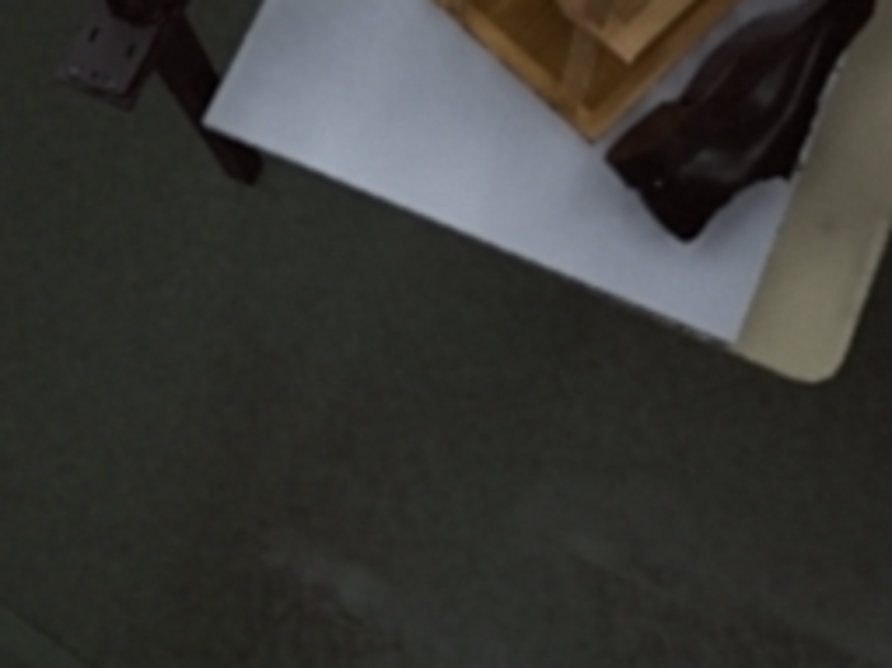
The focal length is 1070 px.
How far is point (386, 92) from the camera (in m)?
1.00
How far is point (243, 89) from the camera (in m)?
1.01
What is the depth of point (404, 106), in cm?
99.3
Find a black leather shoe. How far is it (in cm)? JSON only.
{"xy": [687, 166], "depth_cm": 86.0}
